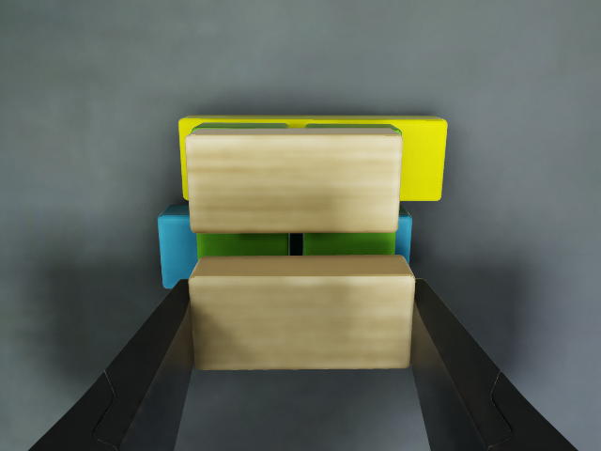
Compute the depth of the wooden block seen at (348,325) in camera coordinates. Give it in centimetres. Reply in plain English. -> The wooden block seen at (348,325) sits 12.8 centimetres from the camera.
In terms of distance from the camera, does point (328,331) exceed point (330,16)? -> no
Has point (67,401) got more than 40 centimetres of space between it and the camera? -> no
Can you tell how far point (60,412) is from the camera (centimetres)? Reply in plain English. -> Seen from the camera, point (60,412) lies at a depth of 20.9 centimetres.
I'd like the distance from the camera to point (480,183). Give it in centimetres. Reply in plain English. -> The camera's distance to point (480,183) comes out to 18.2 centimetres.
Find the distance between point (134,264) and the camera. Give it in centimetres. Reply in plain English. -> From where the picture was taken, point (134,264) is about 19.1 centimetres away.
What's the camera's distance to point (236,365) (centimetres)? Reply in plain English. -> Looking through the camera, point (236,365) is about 13.2 centimetres away.
